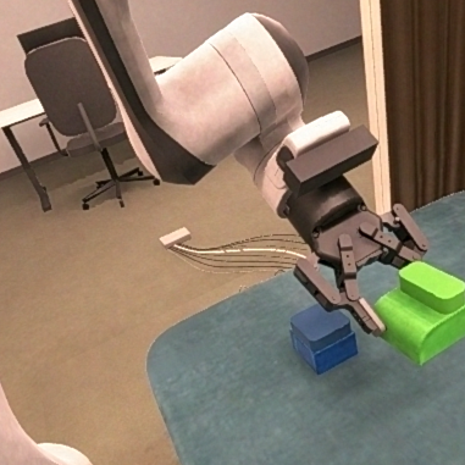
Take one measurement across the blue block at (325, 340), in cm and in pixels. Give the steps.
Actual size ≈ 8.3 cm
Edge pixels: (308, 307), (337, 364)
Apparent size = √((337 - 308)² + (364 - 307)²) = 64 px
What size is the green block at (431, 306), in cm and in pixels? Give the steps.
Actual size ≈ 8.2 cm
Edge pixels: (399, 350), (453, 277)
Apparent size = √((453 - 399)² + (350 - 277)²) = 91 px
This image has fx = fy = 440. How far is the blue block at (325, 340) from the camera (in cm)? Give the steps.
Distance from the camera = focal length × actual size / apparent size = 440 × 8.3 / 64 = 57.1 cm
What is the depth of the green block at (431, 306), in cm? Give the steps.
Distance from the camera = focal length × actual size / apparent size = 440 × 8.2 / 91 = 39.6 cm
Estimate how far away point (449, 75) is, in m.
1.00
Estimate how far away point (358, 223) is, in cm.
46.0
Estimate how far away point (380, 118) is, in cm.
112.4
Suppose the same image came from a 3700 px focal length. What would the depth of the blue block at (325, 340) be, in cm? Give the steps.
Distance from the camera = focal length × actual size / apparent size = 3700 × 8.3 / 64 = 479.8 cm
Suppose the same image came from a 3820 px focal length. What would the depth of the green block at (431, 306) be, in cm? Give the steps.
Distance from the camera = focal length × actual size / apparent size = 3820 × 8.2 / 91 = 344.2 cm
